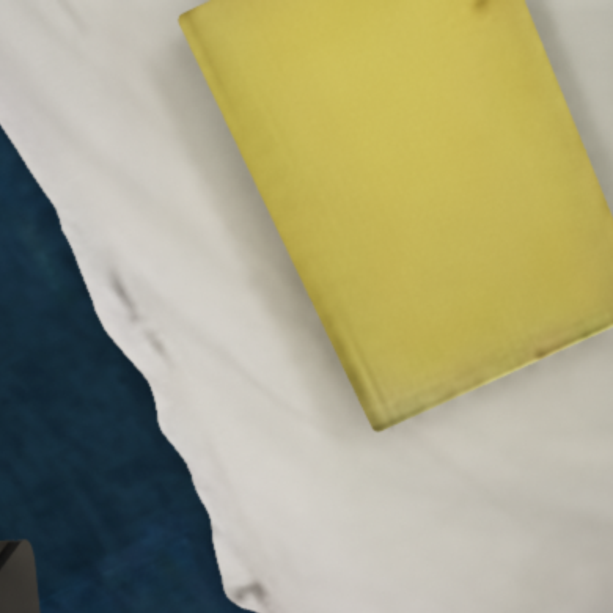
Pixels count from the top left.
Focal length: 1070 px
Query: Work out how far left or right the spot at x=585, y=47 is from the claw. Give it in mm.
Result: 56 to the right
Query: pointing at the spot at x=68, y=139: required horizontal and vertical move
Give it in mm.
Result: 68 to the left; 56 up
Query: How far ahead of your fingertips is the spot at x=585, y=47, counting only the way the gripper faces? Give it in mm. Leave out the unit.
Result: 123
Query: 270 mm forward along the gripper axis — would that still leave it short of the spot at x=68, y=139? Write 1 for yes and 0 for no.
Result: 0
